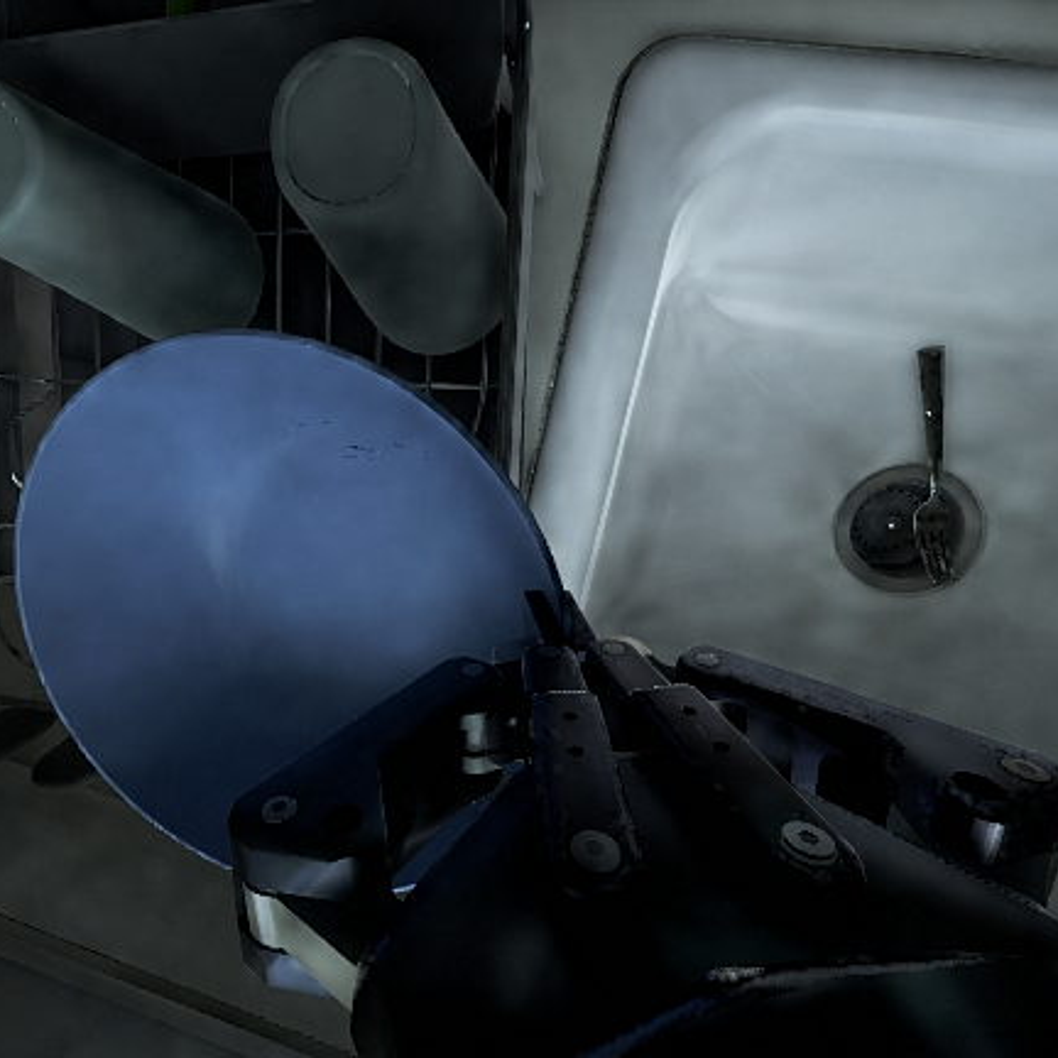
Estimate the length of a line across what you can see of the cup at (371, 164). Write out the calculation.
Real span ≈ 13.5 cm
Endpoints: (308, 54), (474, 342)
Span in pixels = √((474 − 308)² + (342 − 54)²) = 332 px
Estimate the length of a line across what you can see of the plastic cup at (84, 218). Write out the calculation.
Real span ≈ 6.7 cm
Endpoints: (50, 283), (123, 147)
Span in pixels = √((123 − 50)² + (283 − 147)²) = 154 px
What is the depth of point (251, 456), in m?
0.20
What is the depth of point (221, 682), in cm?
22.1
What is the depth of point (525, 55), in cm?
22.2
